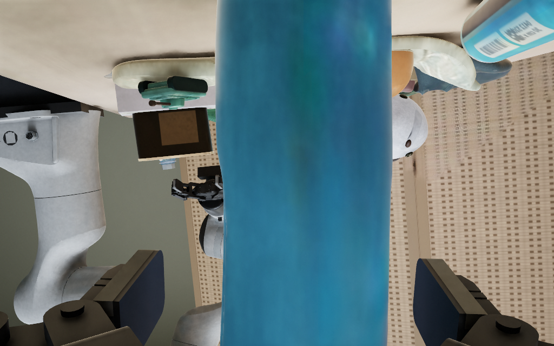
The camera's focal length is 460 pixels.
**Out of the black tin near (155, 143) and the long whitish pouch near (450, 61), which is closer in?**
The long whitish pouch

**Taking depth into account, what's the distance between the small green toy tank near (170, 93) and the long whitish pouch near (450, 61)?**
About 10 inches

